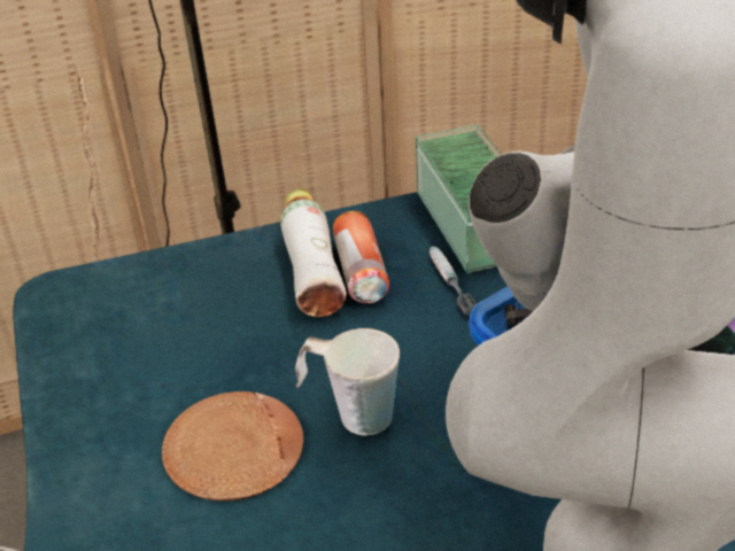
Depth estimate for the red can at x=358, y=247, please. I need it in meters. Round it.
1.4m

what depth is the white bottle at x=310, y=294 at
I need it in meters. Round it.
1.3m

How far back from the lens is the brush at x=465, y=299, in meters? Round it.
1.3m

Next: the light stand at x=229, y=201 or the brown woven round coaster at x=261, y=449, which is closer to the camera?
the brown woven round coaster

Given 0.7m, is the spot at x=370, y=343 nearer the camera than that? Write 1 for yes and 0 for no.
0

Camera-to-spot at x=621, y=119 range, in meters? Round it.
0.6m

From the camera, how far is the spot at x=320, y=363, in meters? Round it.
1.3m

